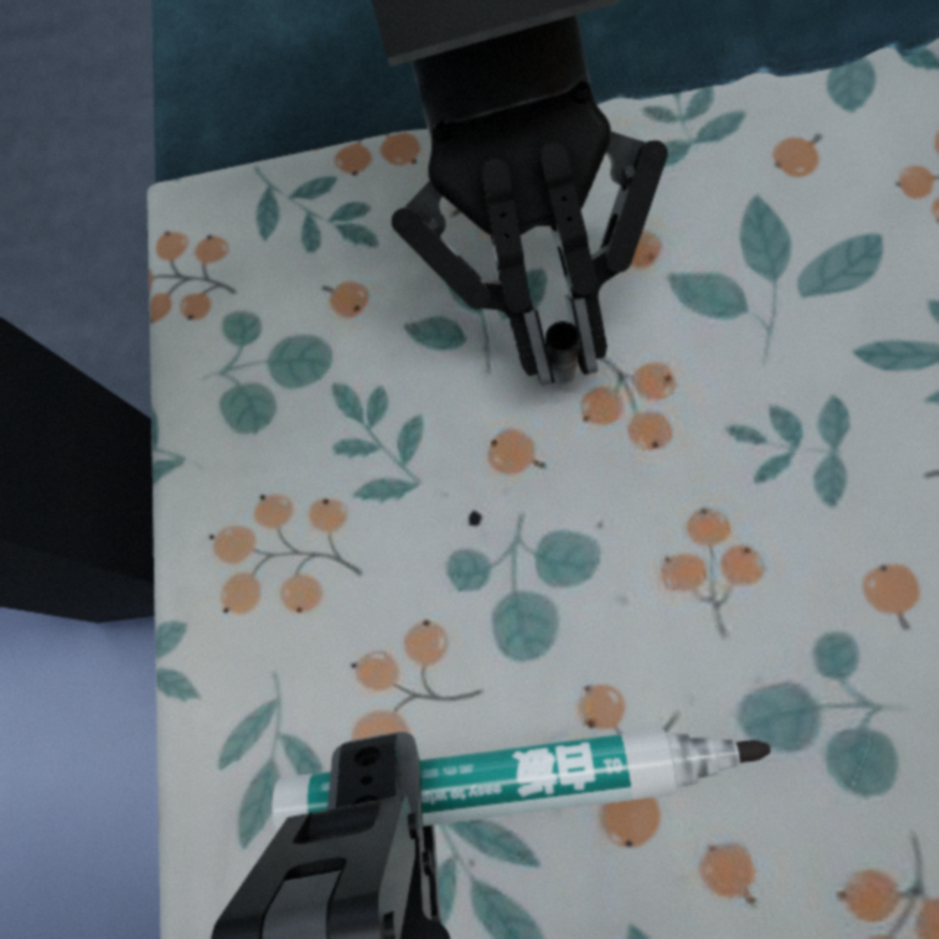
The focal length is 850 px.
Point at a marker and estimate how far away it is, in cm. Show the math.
Pixel: (589, 771)
Edges: (590, 738), (598, 803)
Apparent size = sqrt((598 - 590)**2 + (803 - 738)**2) = 65 px
Real size ~ 1.6 cm
Distance = focal length * real size / apparent size = 850 * 1.6 / 65 = 20.9 cm
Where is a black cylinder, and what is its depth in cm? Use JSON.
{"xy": [568, 335], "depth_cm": 41.4}
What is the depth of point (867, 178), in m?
0.468
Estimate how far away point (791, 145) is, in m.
0.478
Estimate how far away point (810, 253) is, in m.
0.460
